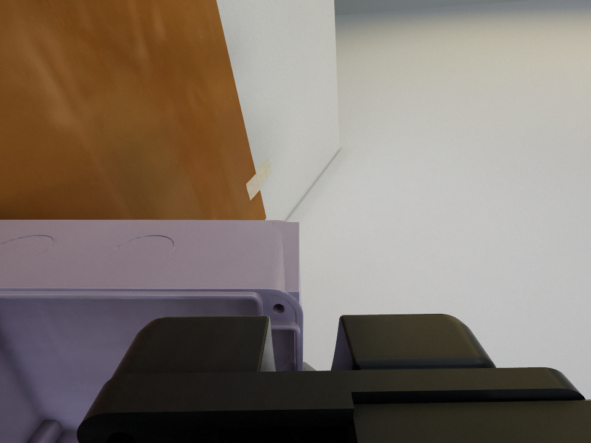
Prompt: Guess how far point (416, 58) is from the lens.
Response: 100.8 cm

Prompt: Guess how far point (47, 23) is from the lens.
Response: 16.0 cm

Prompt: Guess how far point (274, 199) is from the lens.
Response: 40.7 cm

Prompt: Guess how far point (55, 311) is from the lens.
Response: 15.6 cm

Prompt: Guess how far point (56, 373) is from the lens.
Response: 17.4 cm

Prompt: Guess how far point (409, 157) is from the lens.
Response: 53.3 cm

